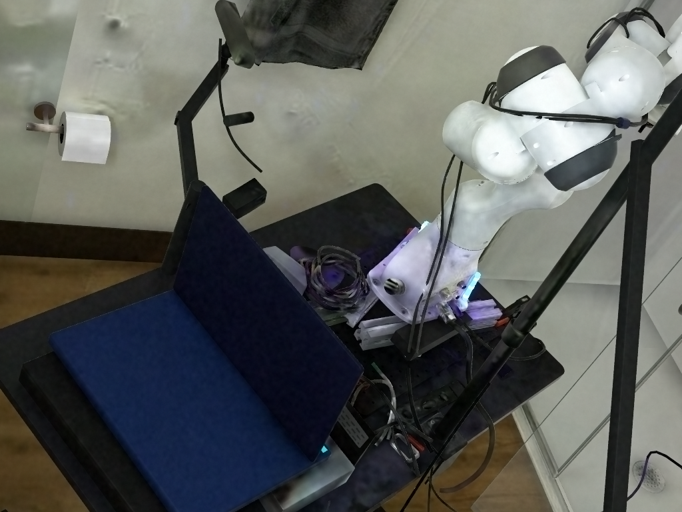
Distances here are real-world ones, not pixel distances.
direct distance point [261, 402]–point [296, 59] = 3.3 feet
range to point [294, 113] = 8.8 feet
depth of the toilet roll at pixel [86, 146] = 8.0 feet
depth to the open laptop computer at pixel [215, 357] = 5.7 feet
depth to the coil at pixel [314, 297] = 6.3 feet
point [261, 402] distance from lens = 5.6 feet
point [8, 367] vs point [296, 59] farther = point [296, 59]
